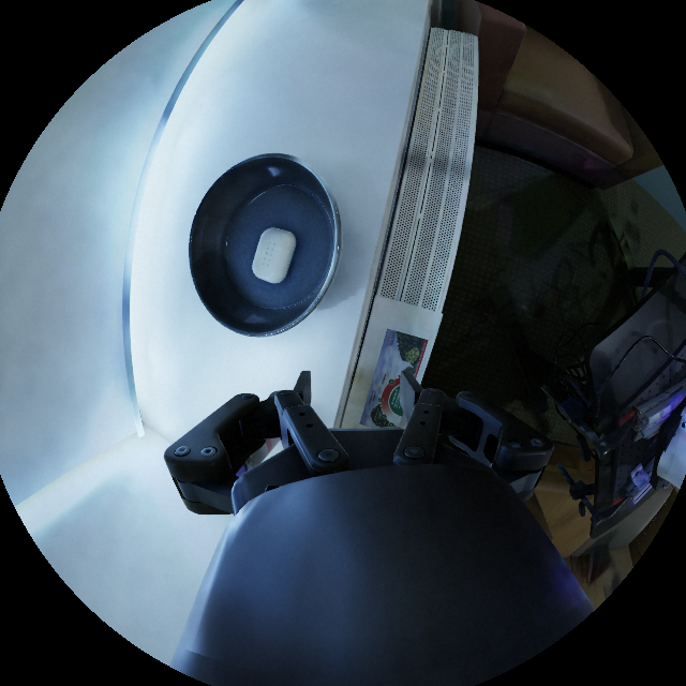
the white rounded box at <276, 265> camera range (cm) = 26
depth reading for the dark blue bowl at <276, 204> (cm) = 25
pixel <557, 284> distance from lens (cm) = 80
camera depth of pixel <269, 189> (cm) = 25
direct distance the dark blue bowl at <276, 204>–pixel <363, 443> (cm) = 27
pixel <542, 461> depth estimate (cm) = 6
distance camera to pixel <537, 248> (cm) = 79
